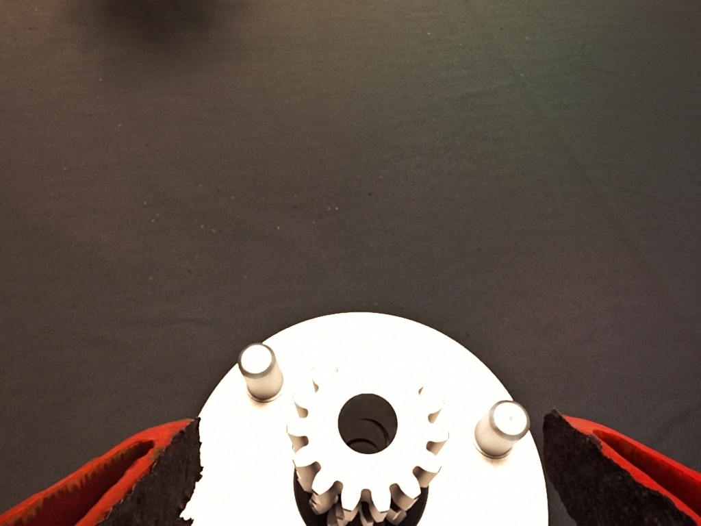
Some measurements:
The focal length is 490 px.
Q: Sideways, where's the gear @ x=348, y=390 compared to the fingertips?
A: Left 0.5 centimetres
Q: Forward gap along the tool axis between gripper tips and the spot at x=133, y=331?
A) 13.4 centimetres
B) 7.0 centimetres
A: A
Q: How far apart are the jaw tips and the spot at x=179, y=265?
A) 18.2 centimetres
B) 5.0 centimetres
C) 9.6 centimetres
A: A
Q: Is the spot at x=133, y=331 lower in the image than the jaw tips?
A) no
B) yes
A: A
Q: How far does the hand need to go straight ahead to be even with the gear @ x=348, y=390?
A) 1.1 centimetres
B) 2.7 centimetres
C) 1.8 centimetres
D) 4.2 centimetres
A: D
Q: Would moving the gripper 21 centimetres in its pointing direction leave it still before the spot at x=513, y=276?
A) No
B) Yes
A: A
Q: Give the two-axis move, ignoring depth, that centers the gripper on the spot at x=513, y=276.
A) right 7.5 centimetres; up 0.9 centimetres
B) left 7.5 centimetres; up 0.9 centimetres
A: A
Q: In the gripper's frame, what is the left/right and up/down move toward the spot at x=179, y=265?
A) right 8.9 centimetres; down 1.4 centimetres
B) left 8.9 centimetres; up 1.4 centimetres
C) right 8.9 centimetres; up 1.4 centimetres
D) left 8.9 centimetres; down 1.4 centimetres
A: B
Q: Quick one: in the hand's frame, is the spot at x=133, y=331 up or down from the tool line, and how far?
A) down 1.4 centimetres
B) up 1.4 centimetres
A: A
